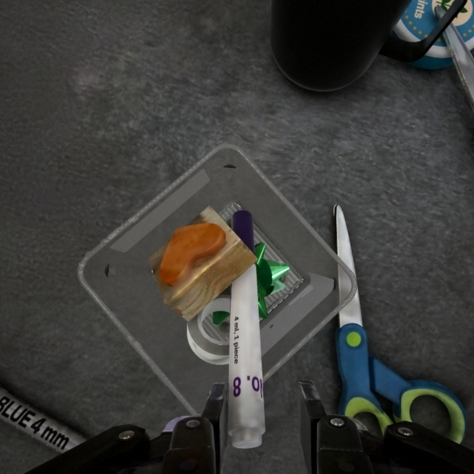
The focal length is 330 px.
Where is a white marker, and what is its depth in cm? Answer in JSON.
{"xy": [251, 387], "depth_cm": 13.8}
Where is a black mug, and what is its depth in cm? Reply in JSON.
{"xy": [324, 37], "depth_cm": 18.4}
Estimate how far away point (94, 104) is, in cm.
24.2
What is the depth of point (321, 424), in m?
0.10
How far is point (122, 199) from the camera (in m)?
0.24
